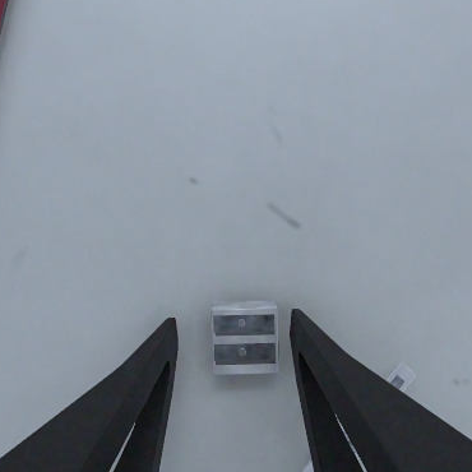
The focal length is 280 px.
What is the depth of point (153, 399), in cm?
9.2
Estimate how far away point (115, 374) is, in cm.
7.1
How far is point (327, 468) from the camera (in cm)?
7.8
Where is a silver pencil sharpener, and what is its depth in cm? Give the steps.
Pixel: (257, 331)
Opposite edges: (211, 338), (277, 336)
Size in pixels = √((277 − 211)² + (338 − 336)²) = 66 px
True size ≈ 2.5 cm
Depth = focal length × true size / size in pixels = 280 × 2.5 / 66 = 10.6 cm
